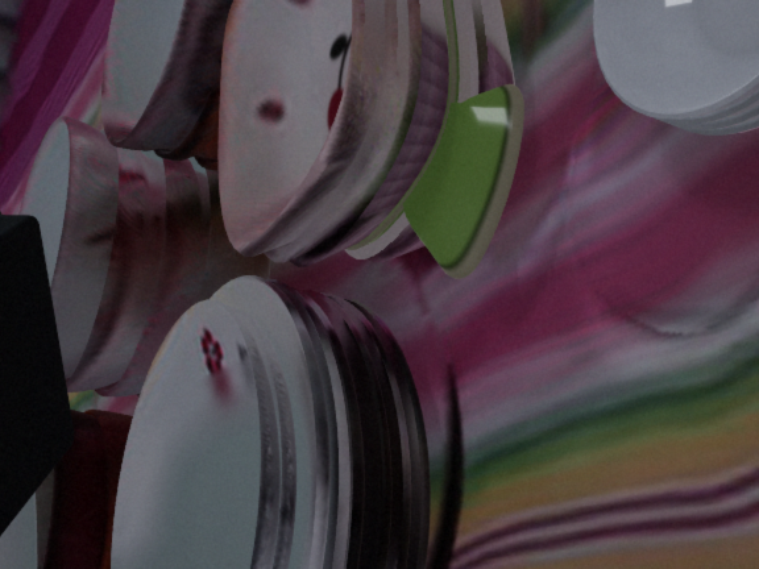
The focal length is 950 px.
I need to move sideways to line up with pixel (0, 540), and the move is 84 mm left.
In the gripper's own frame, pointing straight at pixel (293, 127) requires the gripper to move down.
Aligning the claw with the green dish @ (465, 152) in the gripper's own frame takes 9 mm left and 32 mm down.
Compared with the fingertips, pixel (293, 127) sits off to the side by 74 mm left.
